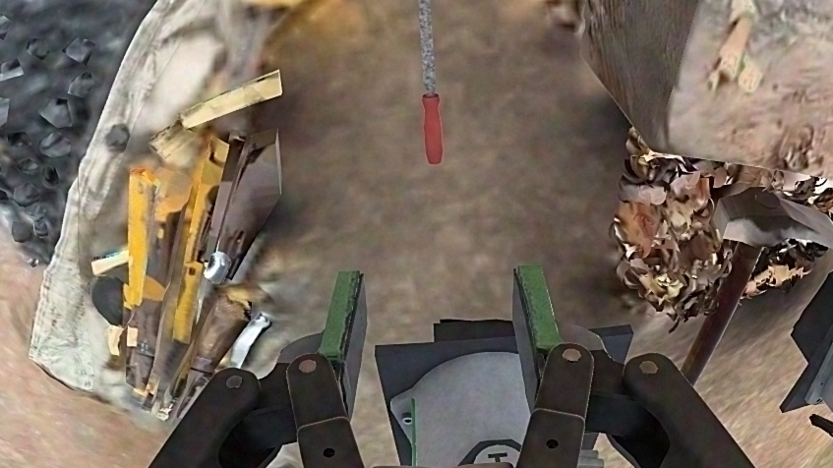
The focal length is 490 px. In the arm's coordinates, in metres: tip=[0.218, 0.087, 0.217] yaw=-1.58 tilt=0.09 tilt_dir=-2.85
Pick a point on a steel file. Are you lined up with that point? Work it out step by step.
Steel file: at (430, 110)
Going straight down, the gripper lands at: (424, 59)
Error right in the picture: about 0.001 m
Error up in the picture: about -0.044 m
Picture right, in the arm's axes = (cos(yaw), sin(yaw)) = (cos(-1.58), sin(-1.58)) = (-0.009, -1.000)
Picture up, in the arm's axes = (-sin(yaw), cos(yaw)) = (1.000, -0.009)
Move = error right * picture right + error up * picture up = 0.001 * (-0.009, -1.000) + (-0.044) * (1.000, -0.009) = (-0.044, -0.001) m
Target = tip + move = (0.218, 0.087) + (-0.044, -0.001) = (0.174, 0.086) m
Length of the move = sqrt((-0.044)^2 + (-0.001)^2) = 0.044 m
Lined up (within 0.02 m)? 0.044 >= 0.02, so no
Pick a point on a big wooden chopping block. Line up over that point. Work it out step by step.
Big wooden chopping block: at (718, 38)
Going straight down, the gripper lands at: (424, 59)
Error right in the picture: about 0.161 m
Error up in the picture: about 0.057 m
Picture right, in the arm's axes = (cos(yaw), sin(yaw)) = (cos(-1.58), sin(-1.58)) = (-0.009, -1.000)
Picture up, in the arm's axes = (-sin(yaw), cos(yaw)) = (1.000, -0.009)
Move = error right * picture right + error up * picture up = 0.161 * (-0.009, -1.000) + 0.057 * (1.000, -0.009) = (0.056, -0.162) m
Target = tip + move = (0.218, 0.087) + (0.056, -0.162) = (0.274, -0.075) m
Length of the move = sqrt(0.056^2 + (-0.162)^2) = 0.171 m
Already lined up (within 0.02 m)? 0.171 >= 0.02, so no
